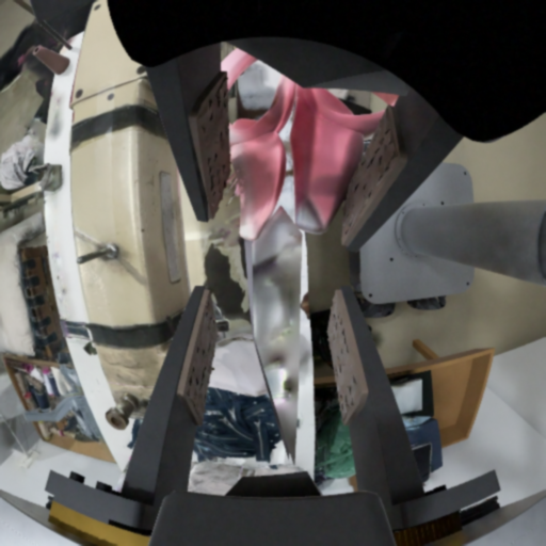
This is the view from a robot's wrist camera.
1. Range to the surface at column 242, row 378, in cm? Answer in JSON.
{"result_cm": 36.1}
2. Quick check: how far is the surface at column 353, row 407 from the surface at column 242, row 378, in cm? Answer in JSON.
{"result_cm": 31.6}
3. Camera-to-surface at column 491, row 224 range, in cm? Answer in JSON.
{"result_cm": 39.5}
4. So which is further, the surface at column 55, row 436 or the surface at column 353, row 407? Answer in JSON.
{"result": "surface at column 55, row 436"}
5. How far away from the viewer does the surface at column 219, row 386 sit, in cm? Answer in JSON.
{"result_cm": 37.7}
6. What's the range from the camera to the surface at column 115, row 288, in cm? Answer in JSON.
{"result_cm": 18.4}
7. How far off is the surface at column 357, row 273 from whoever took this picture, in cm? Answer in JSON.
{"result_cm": 99.4}
